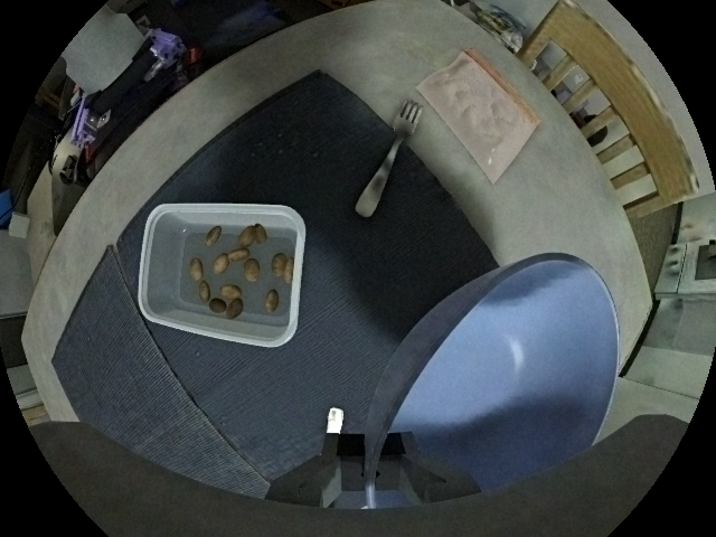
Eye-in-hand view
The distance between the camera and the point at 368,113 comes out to 23.1 centimetres.
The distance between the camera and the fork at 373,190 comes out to 20.8 centimetres.
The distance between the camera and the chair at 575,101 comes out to 27.5 centimetres.
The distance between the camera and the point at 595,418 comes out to 8.4 centimetres.
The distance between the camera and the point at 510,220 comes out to 23.2 centimetres.
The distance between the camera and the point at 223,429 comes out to 20.2 centimetres.
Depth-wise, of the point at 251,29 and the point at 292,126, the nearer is the point at 292,126.
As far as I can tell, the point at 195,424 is 20.2 centimetres from the camera.
